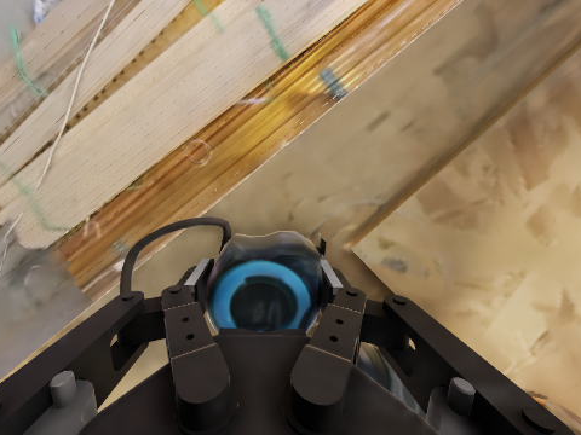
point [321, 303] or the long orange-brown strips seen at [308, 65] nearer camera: point [321, 303]
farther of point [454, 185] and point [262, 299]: point [454, 185]
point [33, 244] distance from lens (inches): 31.5
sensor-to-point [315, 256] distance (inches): 4.7
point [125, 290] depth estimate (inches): 5.2
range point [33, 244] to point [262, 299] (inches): 48.2
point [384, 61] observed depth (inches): 31.6
